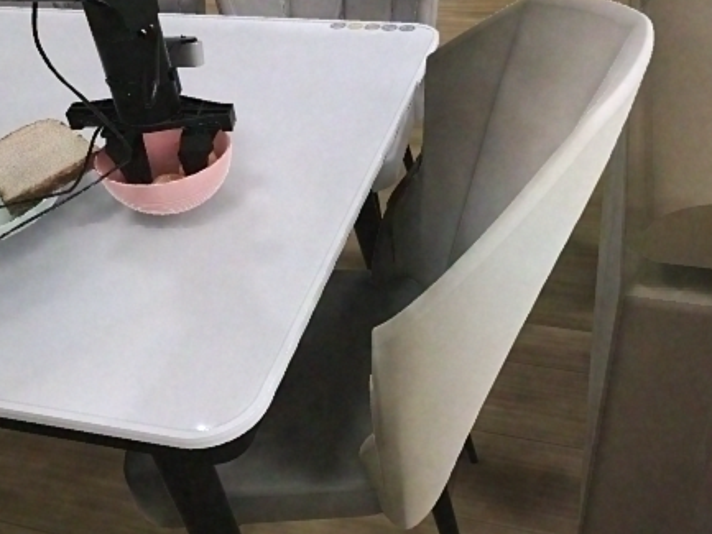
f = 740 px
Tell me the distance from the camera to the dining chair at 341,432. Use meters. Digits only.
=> 0.855
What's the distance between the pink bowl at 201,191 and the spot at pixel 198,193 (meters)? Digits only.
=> 0.004
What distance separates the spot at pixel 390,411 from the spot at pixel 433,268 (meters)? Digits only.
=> 0.386
